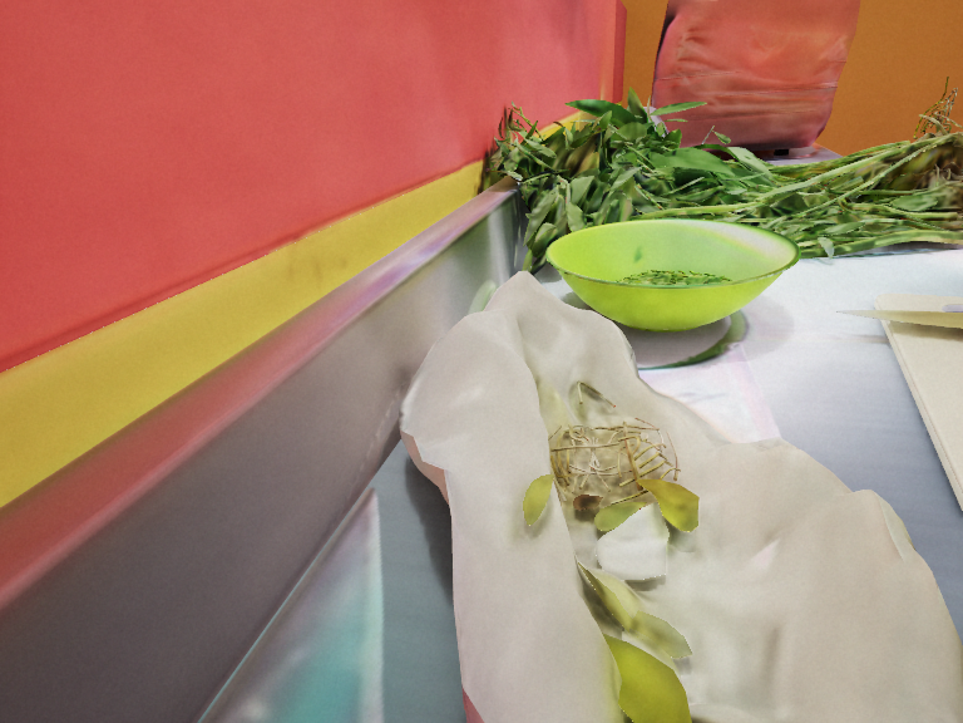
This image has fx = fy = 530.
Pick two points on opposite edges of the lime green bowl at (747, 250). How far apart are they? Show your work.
Actual size ≈ 13.9 cm
Edges: (561, 275), (779, 275)
Apparent size = 779 − 561 = 218 px
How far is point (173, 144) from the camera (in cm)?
20.9
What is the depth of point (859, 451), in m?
0.261
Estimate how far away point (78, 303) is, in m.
0.179
